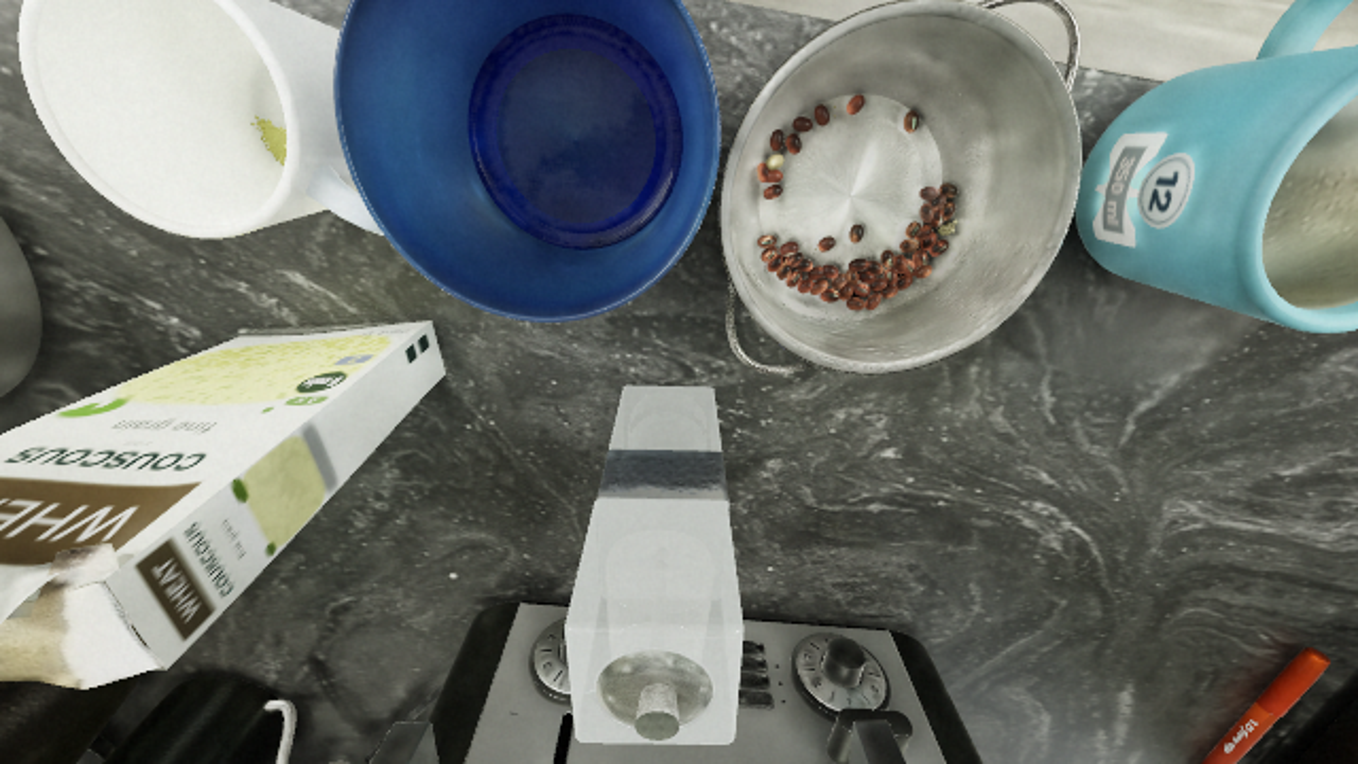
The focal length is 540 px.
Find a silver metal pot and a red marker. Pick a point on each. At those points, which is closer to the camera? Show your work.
Silver metal pot: at (1013, 192), depth ~ 20.9 cm
Red marker: at (1252, 722), depth ~ 36.4 cm
Comparison: 20.9 < 36.4
Closer to the camera: silver metal pot
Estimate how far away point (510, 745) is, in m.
0.24
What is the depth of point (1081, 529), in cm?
31.0
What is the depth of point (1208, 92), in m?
0.18
